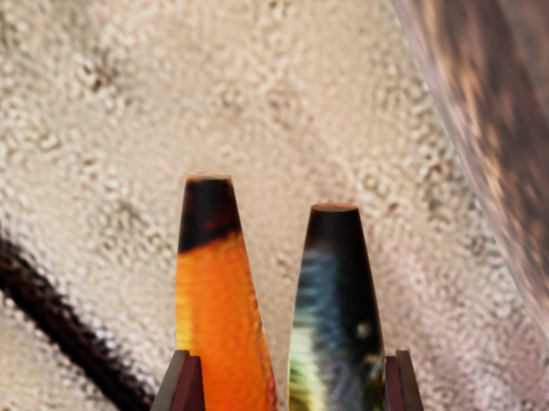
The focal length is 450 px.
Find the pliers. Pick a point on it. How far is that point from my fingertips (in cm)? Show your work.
Where the fingertips would meet: at (293, 381), depth ≈ 12.5 cm
Pliers: at (346, 363), depth ≈ 11.0 cm
Ahead = object depth − fingertip depth = 11.0 − 12.5 = -1.5 cm
Right of the fingertips ≈ 1.4 cm
Down from the fingertips ≈ -0.9 cm
Straight-line distance = √(ahead² + right² + down²) = √((-1.5)² + 1.4² + (-0.9)²) = 2.2 cm
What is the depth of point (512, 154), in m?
0.097
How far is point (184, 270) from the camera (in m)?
0.113
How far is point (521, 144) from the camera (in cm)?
9.0
